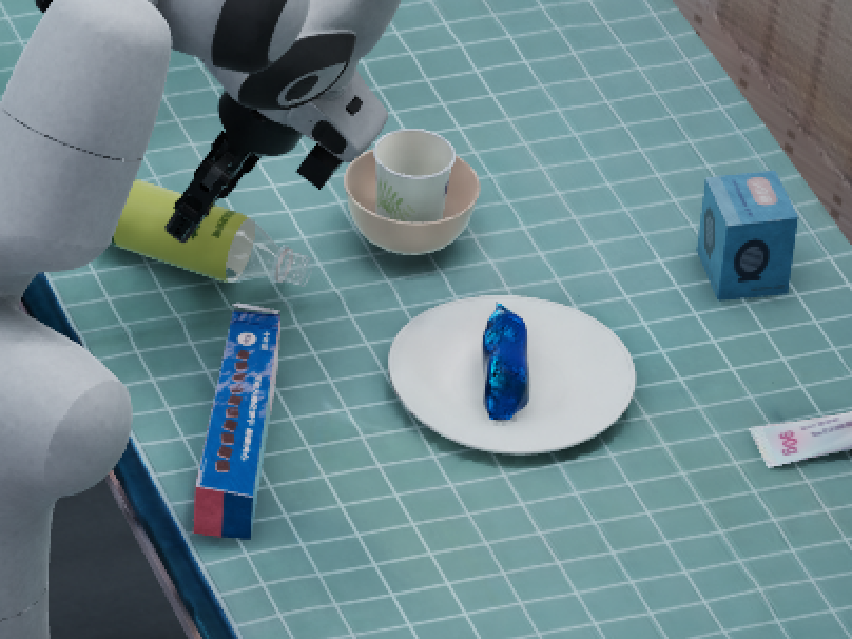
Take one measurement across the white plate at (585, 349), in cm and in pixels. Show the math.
True size ≈ 20.3 cm
Endpoints: (390, 375), (634, 375)
Size in pixels = 634 - 390 = 244 px
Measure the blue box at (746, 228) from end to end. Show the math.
True size ≈ 10.6 cm
Endpoints: (741, 173), (753, 297)
Size in pixels = sqrt((753 - 741)^2 + (297 - 173)^2) = 125 px
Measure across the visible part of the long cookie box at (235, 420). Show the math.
True size ≈ 4.6 cm
Endpoints: (211, 417), (267, 426)
Size in pixels = sqrt((267 - 211)^2 + (426 - 417)^2) = 57 px
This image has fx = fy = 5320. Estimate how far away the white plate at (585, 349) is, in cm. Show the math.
Distance from the camera = focal length * true size / size in pixels = 5320 * 20.3 / 244 = 442.6 cm
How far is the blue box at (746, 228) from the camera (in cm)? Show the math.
Distance from the camera = focal length * true size / size in pixels = 5320 * 10.6 / 125 = 451.1 cm
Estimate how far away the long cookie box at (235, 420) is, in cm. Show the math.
Distance from the camera = focal length * true size / size in pixels = 5320 * 4.6 / 57 = 429.3 cm
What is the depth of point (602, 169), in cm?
467.3
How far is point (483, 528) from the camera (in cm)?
428.3
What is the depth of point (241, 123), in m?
4.37
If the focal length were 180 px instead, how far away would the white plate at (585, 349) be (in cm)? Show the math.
Distance from the camera = focal length * true size / size in pixels = 180 * 20.3 / 244 = 15.0 cm
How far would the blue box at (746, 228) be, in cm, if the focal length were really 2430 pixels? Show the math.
Distance from the camera = focal length * true size / size in pixels = 2430 * 10.6 / 125 = 206.1 cm
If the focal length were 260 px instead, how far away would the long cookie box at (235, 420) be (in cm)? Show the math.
Distance from the camera = focal length * true size / size in pixels = 260 * 4.6 / 57 = 21.0 cm
